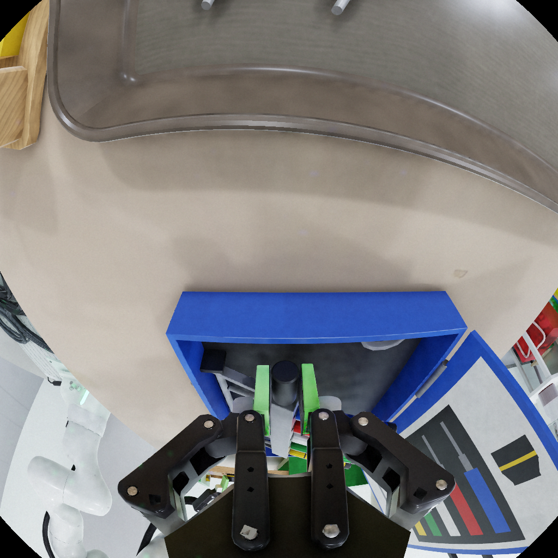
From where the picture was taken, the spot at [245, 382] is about 16.5 cm away.
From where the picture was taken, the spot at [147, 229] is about 12.6 cm away.
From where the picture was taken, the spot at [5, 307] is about 35.6 cm away.
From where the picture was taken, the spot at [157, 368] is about 22.1 cm away.
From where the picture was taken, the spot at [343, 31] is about 6.3 cm away.
